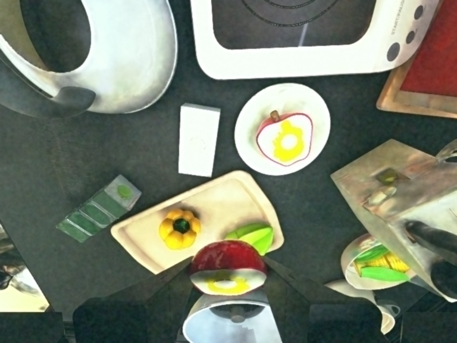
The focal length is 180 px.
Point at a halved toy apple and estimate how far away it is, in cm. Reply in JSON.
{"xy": [209, 267], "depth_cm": 11.4}
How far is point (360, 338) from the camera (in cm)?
6.7
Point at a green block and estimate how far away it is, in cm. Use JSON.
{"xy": [82, 224], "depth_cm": 21.9}
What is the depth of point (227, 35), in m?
0.135
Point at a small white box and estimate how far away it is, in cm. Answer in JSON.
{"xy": [200, 131], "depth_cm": 18.2}
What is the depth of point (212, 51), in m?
0.140
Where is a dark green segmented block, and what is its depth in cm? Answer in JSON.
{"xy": [124, 196], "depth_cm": 21.5}
